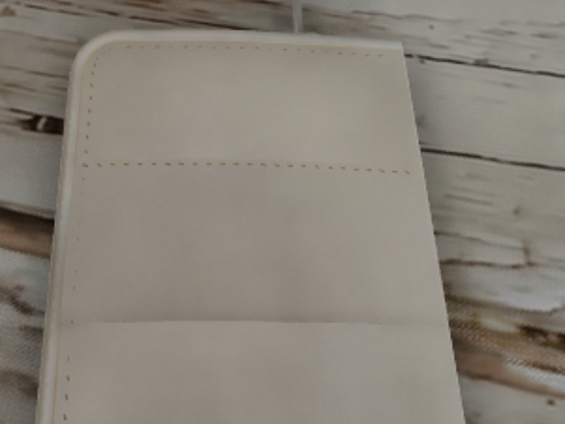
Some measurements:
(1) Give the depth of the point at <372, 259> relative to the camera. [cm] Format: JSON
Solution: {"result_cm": 15.1}
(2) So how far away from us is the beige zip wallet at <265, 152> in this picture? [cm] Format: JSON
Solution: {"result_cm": 15.4}
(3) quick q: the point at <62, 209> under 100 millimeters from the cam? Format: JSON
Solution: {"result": false}
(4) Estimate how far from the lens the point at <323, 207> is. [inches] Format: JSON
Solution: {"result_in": 6.0}
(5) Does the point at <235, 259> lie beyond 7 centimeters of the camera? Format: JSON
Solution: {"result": true}
